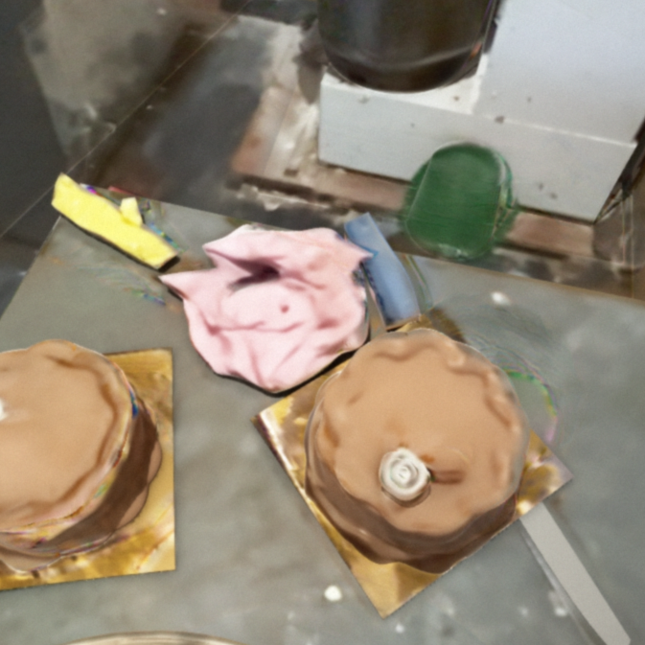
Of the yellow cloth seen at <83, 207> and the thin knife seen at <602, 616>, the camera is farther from the yellow cloth.
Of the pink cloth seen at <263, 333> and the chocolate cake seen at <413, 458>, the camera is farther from the pink cloth.
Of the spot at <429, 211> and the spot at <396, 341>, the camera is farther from the spot at <429, 211>.
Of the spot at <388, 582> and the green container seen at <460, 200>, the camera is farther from the green container seen at <460, 200>.
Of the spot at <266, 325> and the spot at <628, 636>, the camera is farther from the spot at <266, 325>.
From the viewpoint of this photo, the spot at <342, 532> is 471mm away.
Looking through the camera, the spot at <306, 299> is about 540mm away.
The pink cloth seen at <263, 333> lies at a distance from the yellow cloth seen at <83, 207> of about 207mm.
